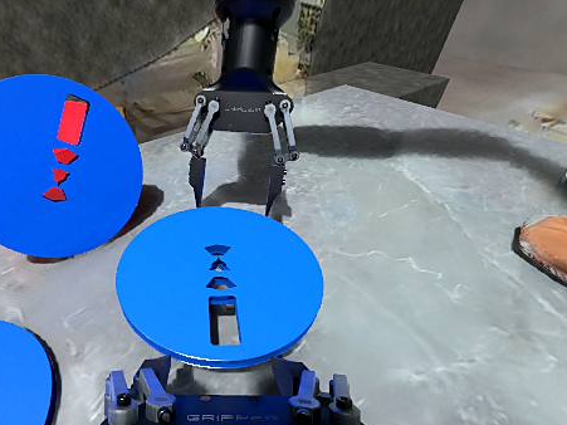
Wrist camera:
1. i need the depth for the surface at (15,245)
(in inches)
9.8
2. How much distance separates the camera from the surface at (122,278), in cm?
22.7
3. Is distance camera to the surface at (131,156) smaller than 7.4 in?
no
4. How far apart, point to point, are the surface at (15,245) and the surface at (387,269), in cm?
38.9
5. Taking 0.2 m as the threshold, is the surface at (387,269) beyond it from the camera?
yes
